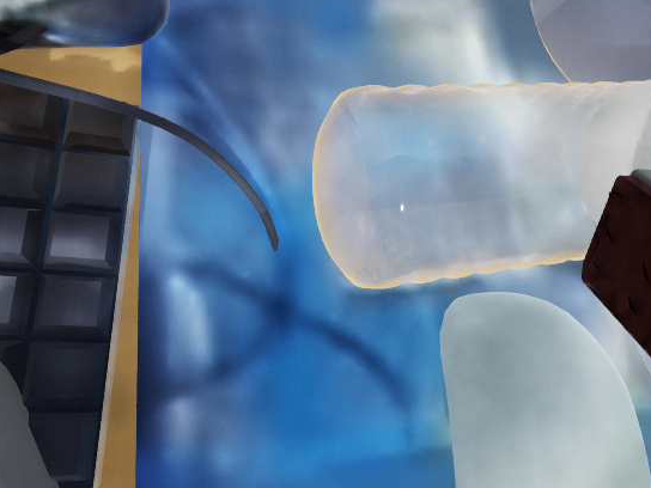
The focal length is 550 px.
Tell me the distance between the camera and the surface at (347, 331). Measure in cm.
18 centimetres

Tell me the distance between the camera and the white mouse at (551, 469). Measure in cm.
14 centimetres

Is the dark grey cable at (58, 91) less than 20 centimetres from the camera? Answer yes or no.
Yes

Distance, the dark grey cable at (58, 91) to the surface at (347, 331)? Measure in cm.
11 centimetres

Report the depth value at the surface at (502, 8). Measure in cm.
24 centimetres

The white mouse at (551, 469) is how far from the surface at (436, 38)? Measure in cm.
17 centimetres

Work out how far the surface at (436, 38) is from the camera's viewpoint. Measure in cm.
23 centimetres

